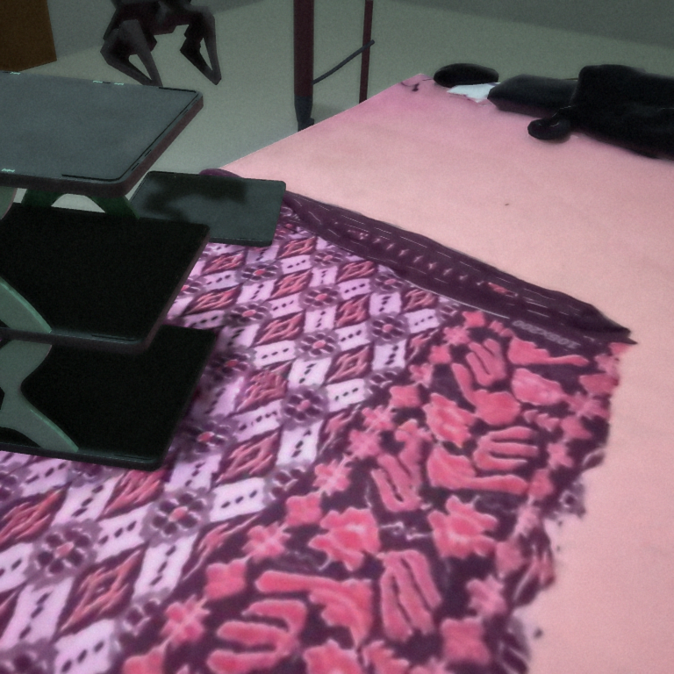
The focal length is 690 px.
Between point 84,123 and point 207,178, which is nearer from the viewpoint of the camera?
point 84,123

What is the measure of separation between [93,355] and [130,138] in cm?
29.0

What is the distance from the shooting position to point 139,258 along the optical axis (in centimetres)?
64.6

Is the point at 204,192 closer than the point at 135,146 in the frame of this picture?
No

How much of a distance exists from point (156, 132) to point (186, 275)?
141 mm

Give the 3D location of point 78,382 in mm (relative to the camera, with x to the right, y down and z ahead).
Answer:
(-262, 46, 703)

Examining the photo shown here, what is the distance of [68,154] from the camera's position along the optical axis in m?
0.497

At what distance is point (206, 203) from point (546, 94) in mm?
827

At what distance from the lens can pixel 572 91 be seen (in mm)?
1498

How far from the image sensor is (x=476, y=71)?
5.337ft

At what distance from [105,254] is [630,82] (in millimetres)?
1197

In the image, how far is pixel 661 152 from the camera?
1329mm

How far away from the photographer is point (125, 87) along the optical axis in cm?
62.3

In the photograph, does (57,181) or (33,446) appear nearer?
(57,181)

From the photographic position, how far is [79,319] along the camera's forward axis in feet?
1.852

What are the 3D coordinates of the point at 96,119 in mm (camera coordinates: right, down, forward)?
(-193, -174, 554)

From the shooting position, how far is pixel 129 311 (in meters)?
0.577
